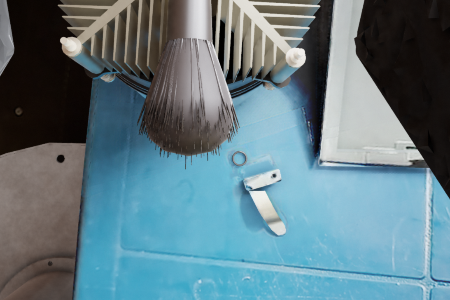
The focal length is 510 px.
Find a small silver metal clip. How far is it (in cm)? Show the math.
Position in the image: (279, 227)
Endpoints: (256, 190), (281, 235)
Size in pixels = √((281 − 256)² + (235 − 190)²) = 51 px
Real size ≈ 3.1 cm
Distance from the camera = focal length × real size / size in pixels = 510 × 3.1 / 51 = 31.0 cm
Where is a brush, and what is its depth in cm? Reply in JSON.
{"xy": [199, 113], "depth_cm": 14.0}
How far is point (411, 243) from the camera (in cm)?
29.3
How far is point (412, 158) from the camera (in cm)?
29.1
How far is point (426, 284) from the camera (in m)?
0.290
